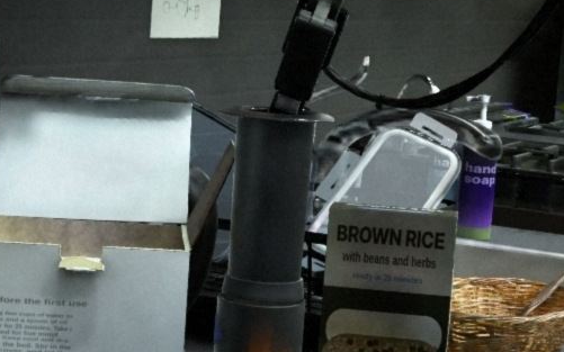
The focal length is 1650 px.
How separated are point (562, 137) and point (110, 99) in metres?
1.697

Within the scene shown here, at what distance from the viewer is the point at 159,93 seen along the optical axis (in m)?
1.336

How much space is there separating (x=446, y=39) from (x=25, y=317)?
6.069 ft

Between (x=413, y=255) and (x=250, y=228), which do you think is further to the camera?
(x=413, y=255)

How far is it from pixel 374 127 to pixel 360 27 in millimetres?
535

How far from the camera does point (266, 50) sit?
2253mm

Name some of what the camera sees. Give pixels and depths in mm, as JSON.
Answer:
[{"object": "dark grey cylinder", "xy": [274, 144], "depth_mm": 1149}]

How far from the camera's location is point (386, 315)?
4.358 ft

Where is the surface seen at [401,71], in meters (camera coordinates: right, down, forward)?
(0.199, -0.174, 2.746)

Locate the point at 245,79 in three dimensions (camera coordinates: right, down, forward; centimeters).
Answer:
(-4.8, -12.9, 220.6)

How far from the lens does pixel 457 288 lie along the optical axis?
169.0cm

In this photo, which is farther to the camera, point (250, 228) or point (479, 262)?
point (479, 262)

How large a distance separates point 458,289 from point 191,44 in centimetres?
54.7

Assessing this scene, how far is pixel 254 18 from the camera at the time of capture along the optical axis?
2.209 meters

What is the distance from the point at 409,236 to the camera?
131.9cm

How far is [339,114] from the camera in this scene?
2521mm

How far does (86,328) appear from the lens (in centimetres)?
118.8

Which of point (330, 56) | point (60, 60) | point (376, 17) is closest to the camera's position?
point (330, 56)
